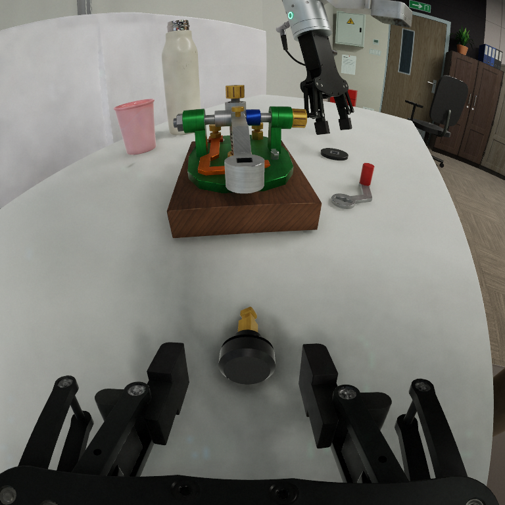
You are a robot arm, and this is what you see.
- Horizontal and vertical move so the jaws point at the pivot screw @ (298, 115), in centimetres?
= 4.9 right, then 14.5 up
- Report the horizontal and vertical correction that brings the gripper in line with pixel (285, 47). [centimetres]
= 5.3 right, then 30.3 up
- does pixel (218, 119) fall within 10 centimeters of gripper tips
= no
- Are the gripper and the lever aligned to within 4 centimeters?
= no
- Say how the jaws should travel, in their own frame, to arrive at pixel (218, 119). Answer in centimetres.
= 2.9 left, then 13.9 up, then 17.3 forward
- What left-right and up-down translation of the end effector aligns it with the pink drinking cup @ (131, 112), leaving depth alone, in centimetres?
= 17.7 left, then 20.1 up
